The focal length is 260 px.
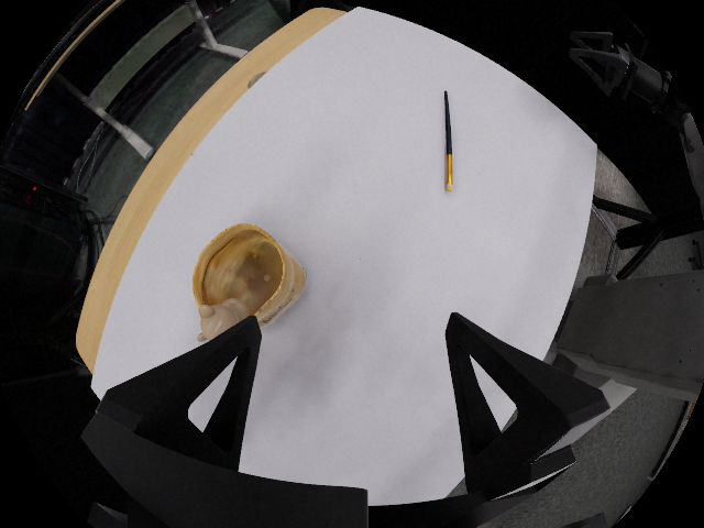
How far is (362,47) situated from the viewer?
28.0 cm

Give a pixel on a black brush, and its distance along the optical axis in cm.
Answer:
[447,136], 25.5 cm

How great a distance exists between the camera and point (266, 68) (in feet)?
0.982

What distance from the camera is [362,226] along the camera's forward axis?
0.247 m

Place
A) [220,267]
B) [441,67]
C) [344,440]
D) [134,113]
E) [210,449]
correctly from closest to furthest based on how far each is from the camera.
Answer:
[210,449], [220,267], [344,440], [441,67], [134,113]

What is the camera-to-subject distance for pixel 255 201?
0.820 feet

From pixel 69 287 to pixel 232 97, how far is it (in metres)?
1.520

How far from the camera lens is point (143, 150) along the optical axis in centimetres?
90.8

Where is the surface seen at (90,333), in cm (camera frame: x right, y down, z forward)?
(-42.6, 11.4, 24.9)

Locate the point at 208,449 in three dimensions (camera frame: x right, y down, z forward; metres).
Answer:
(-0.048, 0.062, 0.060)

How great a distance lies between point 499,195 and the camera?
252mm

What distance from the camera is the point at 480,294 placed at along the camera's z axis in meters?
0.239

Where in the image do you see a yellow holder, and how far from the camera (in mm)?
(264,279), 236 mm

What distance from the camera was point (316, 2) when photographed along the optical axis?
0.798 m

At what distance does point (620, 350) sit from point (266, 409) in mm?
567

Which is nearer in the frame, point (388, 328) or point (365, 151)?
point (388, 328)

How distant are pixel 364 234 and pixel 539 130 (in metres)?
0.310

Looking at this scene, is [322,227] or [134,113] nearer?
[322,227]

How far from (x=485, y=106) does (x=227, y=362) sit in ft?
1.268
